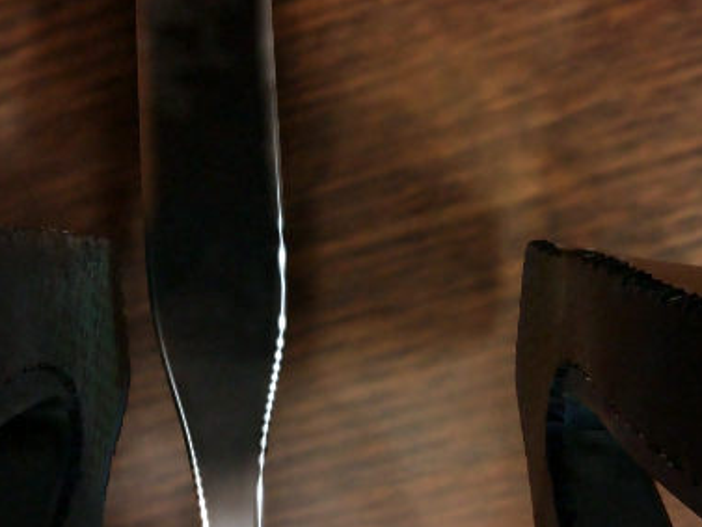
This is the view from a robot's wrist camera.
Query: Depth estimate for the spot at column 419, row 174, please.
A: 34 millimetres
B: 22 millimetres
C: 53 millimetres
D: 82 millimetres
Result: D: 82 millimetres
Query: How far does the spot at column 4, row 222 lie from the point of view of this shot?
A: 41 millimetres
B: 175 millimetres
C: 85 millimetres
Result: C: 85 millimetres
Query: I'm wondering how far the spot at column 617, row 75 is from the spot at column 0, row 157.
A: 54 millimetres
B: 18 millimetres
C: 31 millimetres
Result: A: 54 millimetres
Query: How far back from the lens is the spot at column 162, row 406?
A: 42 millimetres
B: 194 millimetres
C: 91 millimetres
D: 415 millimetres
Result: C: 91 millimetres
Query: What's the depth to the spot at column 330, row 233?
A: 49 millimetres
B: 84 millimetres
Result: B: 84 millimetres
